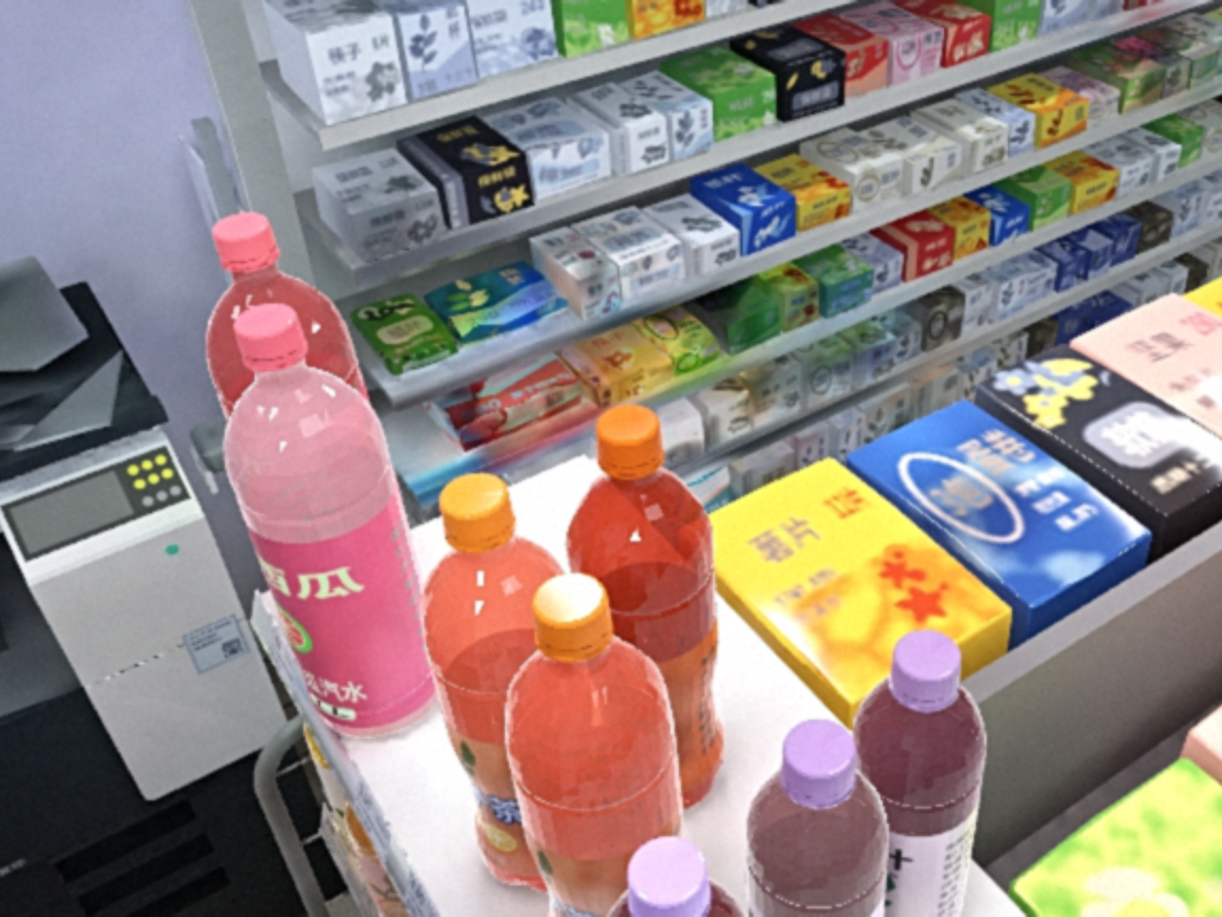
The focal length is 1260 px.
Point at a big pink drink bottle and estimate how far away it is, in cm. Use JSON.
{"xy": [346, 627], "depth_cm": 70.7}
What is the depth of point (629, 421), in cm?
58.9
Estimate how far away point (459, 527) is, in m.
0.544
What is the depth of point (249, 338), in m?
0.613
